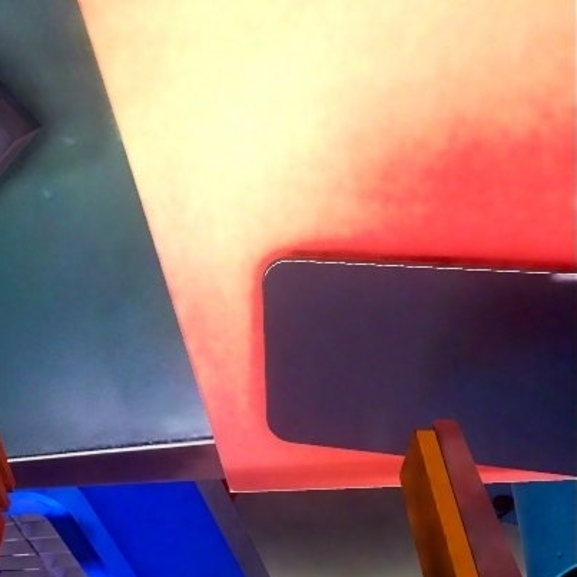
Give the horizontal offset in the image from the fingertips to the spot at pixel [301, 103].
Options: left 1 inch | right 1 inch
right 1 inch
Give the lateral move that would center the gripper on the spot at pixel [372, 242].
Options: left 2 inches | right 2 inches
right 2 inches
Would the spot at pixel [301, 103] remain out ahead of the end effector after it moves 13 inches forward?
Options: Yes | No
No
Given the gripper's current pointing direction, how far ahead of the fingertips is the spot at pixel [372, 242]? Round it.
4 inches
